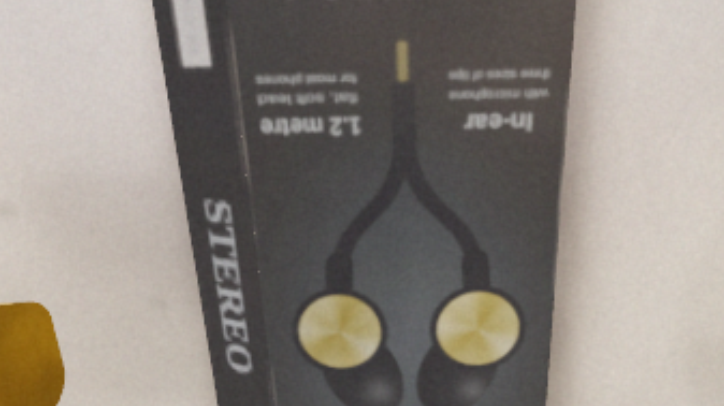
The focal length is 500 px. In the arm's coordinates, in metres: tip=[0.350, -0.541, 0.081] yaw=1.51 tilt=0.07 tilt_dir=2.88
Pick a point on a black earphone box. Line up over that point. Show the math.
Black earphone box: at (409, 119)
Spot straight below the gripper: (397, 263)
Error right in the image: about 0.002 m
Error up in the image: about 0.032 m
Image right, in the arm's axes = (cos(yaw), sin(yaw)) = (cos(1.51), sin(1.51)) = (0.061, 0.998)
Image up, in the arm's axes = (-sin(yaw), cos(yaw)) = (-0.998, 0.061)
Move = error right * image right + error up * image up = 0.002 * (0.061, 0.998) + 0.032 * (-0.998, 0.061) = (-0.032, 0.004) m
Target = tip + move = (0.350, -0.541) + (-0.032, 0.004) = (0.318, -0.537) m
Distance to move = sqrt((-0.032)^2 + 0.004^2) = 0.032 m
Lined up before moving (within 0.02 m)? 0.032 >= 0.02, so no
